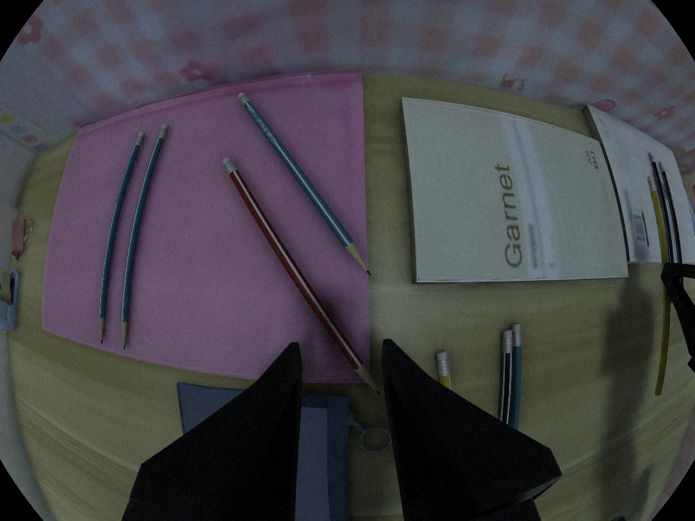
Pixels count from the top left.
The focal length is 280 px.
fingertip move to the cream notebook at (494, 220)	10.1 cm to the right / 3.3 cm up / 7.2 cm forward.
closer object to fingertips the yellow pencil at (443, 357) vs the teal pencil at (515, 332)	The yellow pencil.
TCP aim correction toward the surface at (113, 139)	23.1 cm to the left / 10.7 cm up.
